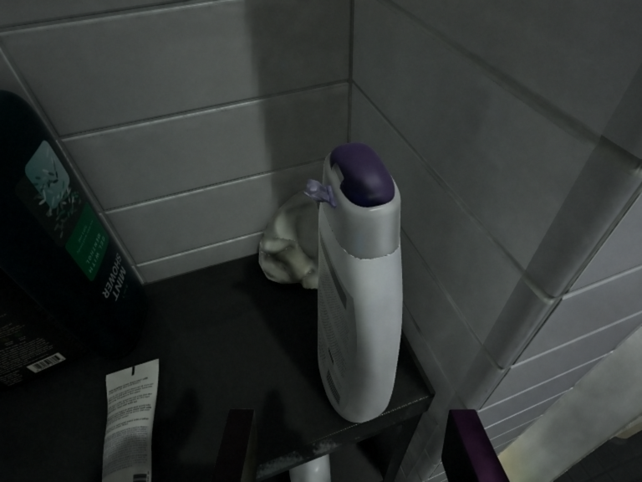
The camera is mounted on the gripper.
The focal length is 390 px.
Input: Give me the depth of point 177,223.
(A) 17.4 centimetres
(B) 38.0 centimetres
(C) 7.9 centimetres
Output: B
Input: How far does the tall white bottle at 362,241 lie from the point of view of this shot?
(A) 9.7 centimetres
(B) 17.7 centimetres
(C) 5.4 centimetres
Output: B
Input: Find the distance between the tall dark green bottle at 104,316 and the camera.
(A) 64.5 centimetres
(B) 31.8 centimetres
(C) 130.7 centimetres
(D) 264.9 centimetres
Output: B
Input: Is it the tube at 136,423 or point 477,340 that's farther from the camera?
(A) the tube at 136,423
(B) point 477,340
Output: A
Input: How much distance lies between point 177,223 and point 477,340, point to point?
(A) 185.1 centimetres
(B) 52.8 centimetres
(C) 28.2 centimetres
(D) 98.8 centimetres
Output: C
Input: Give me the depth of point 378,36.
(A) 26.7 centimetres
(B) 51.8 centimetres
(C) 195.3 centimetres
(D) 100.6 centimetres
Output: A
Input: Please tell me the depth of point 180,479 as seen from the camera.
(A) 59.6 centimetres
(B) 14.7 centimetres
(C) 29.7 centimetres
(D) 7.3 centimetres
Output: C
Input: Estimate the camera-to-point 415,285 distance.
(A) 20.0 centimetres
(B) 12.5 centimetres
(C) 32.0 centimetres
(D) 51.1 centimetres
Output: C
